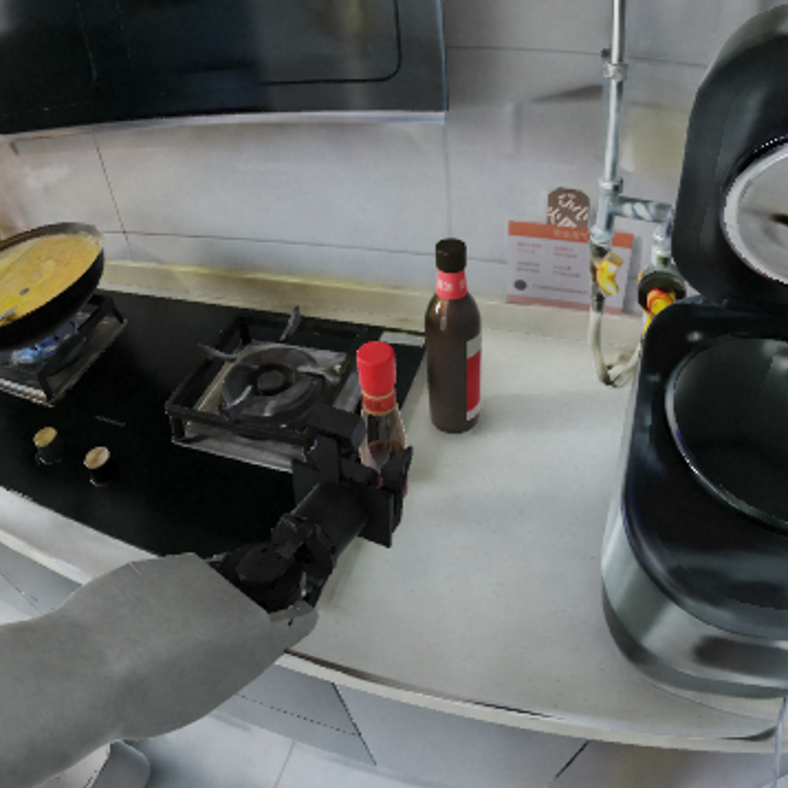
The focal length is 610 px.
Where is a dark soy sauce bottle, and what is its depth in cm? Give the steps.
Position in the image: (461, 401)
Opposite edges: (424, 335), (481, 335)
Size in the image = 481 - 424 = 57 px
True size ≈ 6.2 cm
Depth = focal length * true size / size in the image = 610 * 6.2 / 57 = 66.4 cm
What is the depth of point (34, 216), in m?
1.10
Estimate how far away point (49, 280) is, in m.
0.84
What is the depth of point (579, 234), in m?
0.77
